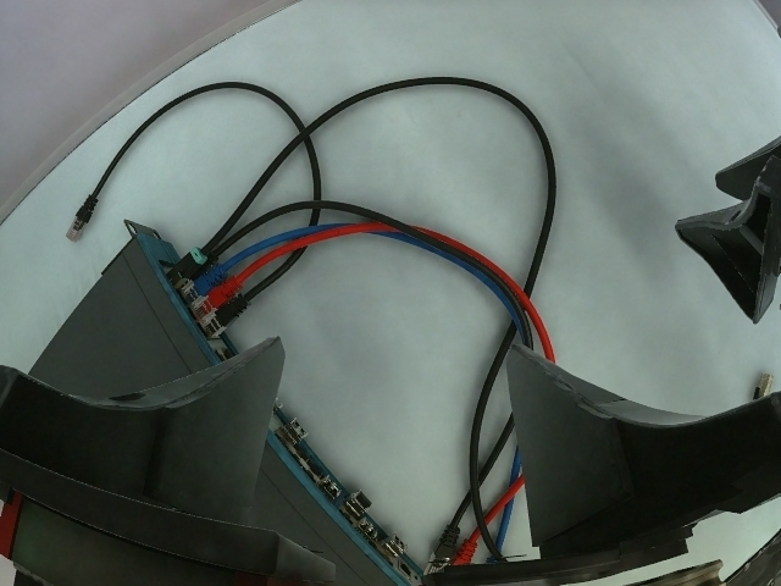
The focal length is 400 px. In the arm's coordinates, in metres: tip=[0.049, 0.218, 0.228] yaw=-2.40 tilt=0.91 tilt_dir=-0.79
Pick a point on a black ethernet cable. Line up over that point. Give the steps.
Black ethernet cable: pixel (488, 274)
Where the gripper would land: (404, 331)
Offset right in the image ≈ 0.052 m
Offset up in the image ≈ 0.036 m
Image right, in the arm's axes = (cos(yaw), sin(yaw)) = (cos(-2.40), sin(-2.40)) = (-0.737, -0.675)
Image up, in the arm's axes = (-sin(yaw), cos(yaw)) = (0.675, -0.737)
Move = offset right × image right + offset up × image up = 0.052 × (-0.737, -0.675) + 0.036 × (0.675, -0.737) = (-0.014, -0.062) m
Goal = tip + move = (0.049, 0.218) + (-0.014, -0.062) = (0.035, 0.156) m
Distance to move = √((-0.014)² + (-0.062)²) = 0.064 m
Lined up before the move (within 0.02 m)? 0.064 ≥ 0.02, so no
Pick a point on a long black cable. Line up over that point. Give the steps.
Long black cable: pixel (208, 247)
Where the gripper would land: (404, 331)
Offset right in the image ≈ -0.133 m
Offset up in the image ≈ 0.052 m
Image right, in the arm's axes = (cos(yaw), sin(yaw)) = (cos(-2.40), sin(-2.40)) = (-0.737, -0.675)
Image up, in the arm's axes = (-sin(yaw), cos(yaw)) = (0.675, -0.737)
Move = offset right × image right + offset up × image up = -0.133 × (-0.737, -0.675) + 0.052 × (0.675, -0.737) = (0.133, 0.051) m
Goal = tip + move = (0.049, 0.218) + (0.133, 0.051) = (0.182, 0.269) m
Distance to move = √(0.133² + 0.051²) = 0.142 m
Lined up before the move (within 0.02 m)? 0.142 ≥ 0.02, so no
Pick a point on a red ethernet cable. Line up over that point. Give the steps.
Red ethernet cable: pixel (352, 230)
Where the gripper would land: (404, 331)
Offset right in the image ≈ -0.035 m
Offset up in the image ≈ 0.065 m
Image right, in the arm's axes = (cos(yaw), sin(yaw)) = (cos(-2.40), sin(-2.40)) = (-0.737, -0.675)
Image up, in the arm's axes = (-sin(yaw), cos(yaw)) = (0.675, -0.737)
Move = offset right × image right + offset up × image up = -0.035 × (-0.737, -0.675) + 0.065 × (0.675, -0.737) = (0.070, -0.024) m
Goal = tip + move = (0.049, 0.218) + (0.070, -0.024) = (0.119, 0.194) m
Distance to move = √(0.070² + (-0.024)²) = 0.074 m
Lined up before the move (within 0.02 m)? 0.074 ≥ 0.02, so no
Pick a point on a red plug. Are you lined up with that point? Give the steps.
Red plug: pixel (223, 291)
Where the gripper would land: (404, 331)
Offset right in the image ≈ -0.125 m
Offset up in the image ≈ 0.024 m
Image right, in the arm's axes = (cos(yaw), sin(yaw)) = (cos(-2.40), sin(-2.40)) = (-0.737, -0.675)
Image up, in the arm's axes = (-sin(yaw), cos(yaw)) = (0.675, -0.737)
Move = offset right × image right + offset up × image up = -0.125 × (-0.737, -0.675) + 0.024 × (0.675, -0.737) = (0.108, 0.067) m
Goal = tip + move = (0.049, 0.218) + (0.108, 0.067) = (0.157, 0.285) m
Distance to move = √(0.108² + 0.067²) = 0.127 m
Lined up (within 0.02 m)? 0.127 ≥ 0.02, so no
